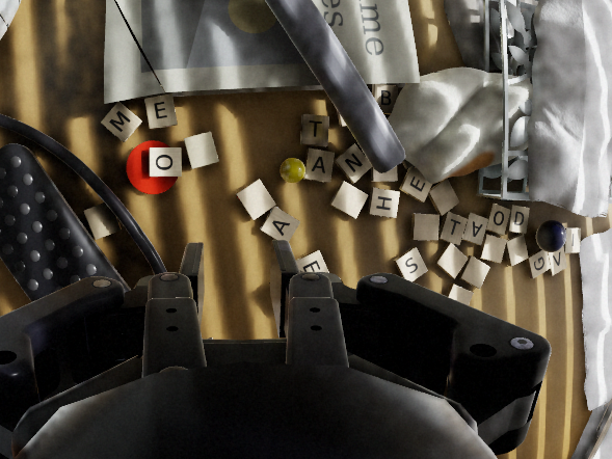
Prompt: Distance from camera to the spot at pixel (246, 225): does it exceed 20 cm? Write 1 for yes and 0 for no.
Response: 1

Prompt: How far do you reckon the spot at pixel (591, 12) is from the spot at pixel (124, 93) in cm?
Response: 33.1 cm

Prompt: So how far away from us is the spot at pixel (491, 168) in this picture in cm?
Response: 35.5 cm

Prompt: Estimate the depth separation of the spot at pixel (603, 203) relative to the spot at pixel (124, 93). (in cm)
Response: 4.7 cm

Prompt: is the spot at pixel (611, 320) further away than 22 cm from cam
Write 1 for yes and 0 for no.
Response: 1

